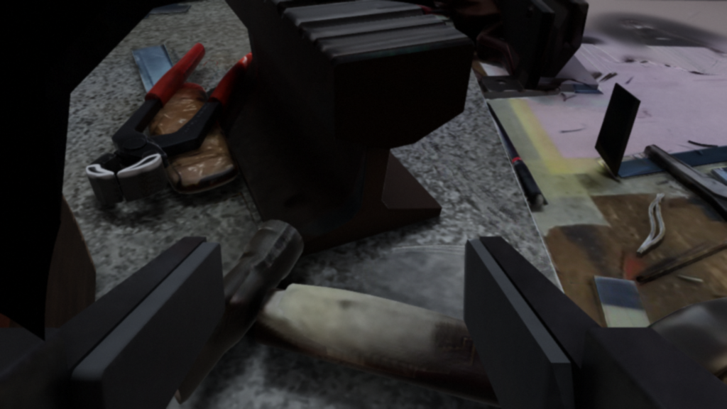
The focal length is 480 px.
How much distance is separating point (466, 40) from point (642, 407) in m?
0.159

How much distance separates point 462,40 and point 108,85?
33.2 cm

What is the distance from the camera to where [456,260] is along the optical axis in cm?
24.5

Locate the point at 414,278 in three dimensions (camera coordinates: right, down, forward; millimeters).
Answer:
(25, 36, 235)

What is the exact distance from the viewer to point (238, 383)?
188mm

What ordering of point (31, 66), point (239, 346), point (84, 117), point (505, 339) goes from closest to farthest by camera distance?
point (31, 66)
point (505, 339)
point (239, 346)
point (84, 117)

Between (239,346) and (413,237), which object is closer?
(239,346)

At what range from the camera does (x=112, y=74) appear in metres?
0.412

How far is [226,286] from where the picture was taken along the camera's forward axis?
19.1 cm

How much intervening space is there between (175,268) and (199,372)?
11.7 centimetres

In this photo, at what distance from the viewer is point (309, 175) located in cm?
27.0

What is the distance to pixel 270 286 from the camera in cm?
21.0

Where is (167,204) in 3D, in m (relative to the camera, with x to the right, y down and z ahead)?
(-0.113, 0.000, 0.274)

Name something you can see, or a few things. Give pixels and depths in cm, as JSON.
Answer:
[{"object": "small flat strip", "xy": [627, 309], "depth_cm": 25.4}, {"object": "long thin dark rod", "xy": [667, 268], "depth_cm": 27.7}]

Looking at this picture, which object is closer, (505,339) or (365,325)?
(505,339)

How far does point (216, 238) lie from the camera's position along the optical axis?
0.254 metres

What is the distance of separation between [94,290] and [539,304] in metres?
0.217

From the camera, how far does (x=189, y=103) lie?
13.54 inches
